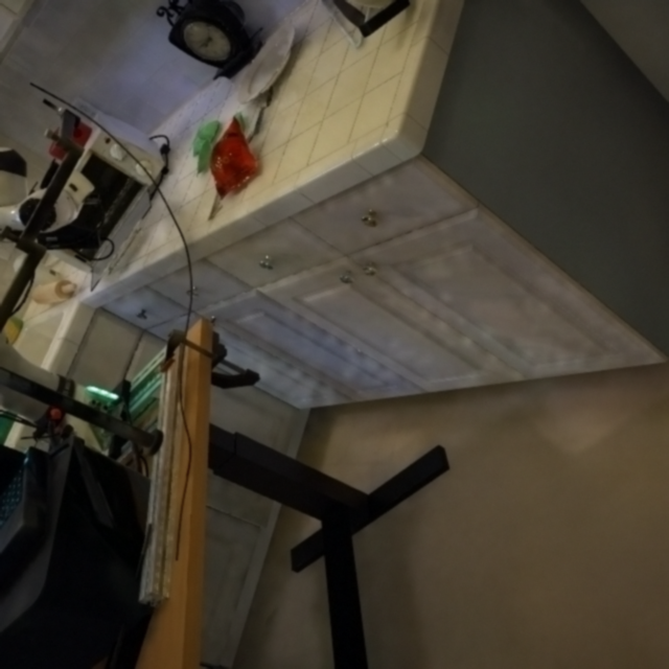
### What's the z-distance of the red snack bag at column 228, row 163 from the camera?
~1.50 m

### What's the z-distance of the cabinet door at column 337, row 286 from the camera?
~1.66 m

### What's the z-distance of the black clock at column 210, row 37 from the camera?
~1.85 m

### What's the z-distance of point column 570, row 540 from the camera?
~1.66 m

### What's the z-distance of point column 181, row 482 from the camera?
~1.42 m

